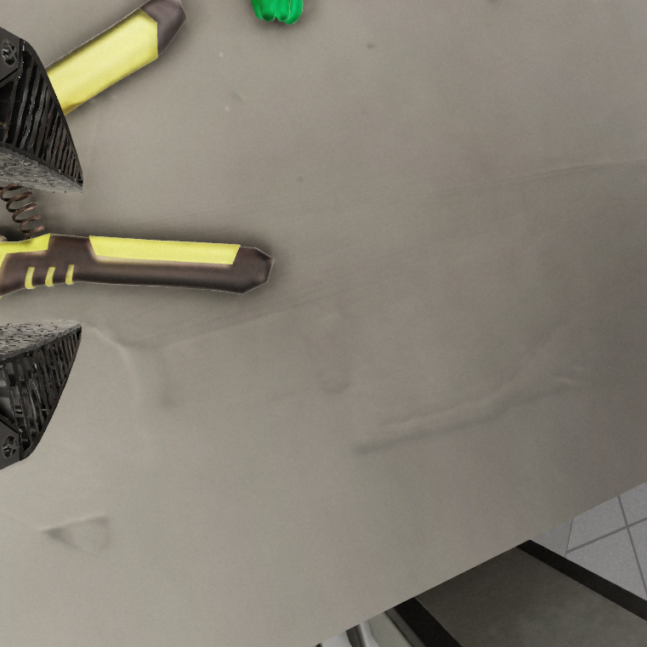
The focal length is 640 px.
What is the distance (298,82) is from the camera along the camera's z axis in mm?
286

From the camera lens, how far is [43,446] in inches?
10.06

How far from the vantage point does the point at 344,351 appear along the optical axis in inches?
11.16

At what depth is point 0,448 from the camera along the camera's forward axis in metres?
0.14

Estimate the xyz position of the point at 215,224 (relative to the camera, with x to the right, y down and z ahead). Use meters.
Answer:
(-0.046, -0.042, 0.275)

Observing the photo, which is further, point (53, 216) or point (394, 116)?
point (394, 116)

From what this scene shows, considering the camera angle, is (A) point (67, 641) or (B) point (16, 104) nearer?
(B) point (16, 104)

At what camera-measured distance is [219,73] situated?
0.916ft

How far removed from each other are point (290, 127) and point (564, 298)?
0.15 meters

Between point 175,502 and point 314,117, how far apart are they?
17.6 cm

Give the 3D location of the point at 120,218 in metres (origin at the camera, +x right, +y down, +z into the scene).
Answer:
(-0.084, -0.044, 0.267)

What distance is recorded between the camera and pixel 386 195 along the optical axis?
0.957 ft

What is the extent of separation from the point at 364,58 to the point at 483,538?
0.23 m

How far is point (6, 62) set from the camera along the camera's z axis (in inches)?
5.38

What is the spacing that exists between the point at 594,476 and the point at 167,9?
28.1cm

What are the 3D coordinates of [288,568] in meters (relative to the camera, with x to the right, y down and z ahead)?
(-0.015, 0.104, 0.273)

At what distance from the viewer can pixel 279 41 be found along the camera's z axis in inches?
11.24

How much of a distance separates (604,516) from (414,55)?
3.549ft

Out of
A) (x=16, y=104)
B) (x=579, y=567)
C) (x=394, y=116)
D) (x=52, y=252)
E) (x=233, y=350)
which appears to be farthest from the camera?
(x=579, y=567)

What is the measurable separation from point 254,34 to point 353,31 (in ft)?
0.15

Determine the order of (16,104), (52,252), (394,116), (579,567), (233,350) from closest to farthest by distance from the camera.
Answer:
(16,104) → (52,252) → (233,350) → (394,116) → (579,567)

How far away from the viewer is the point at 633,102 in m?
0.32
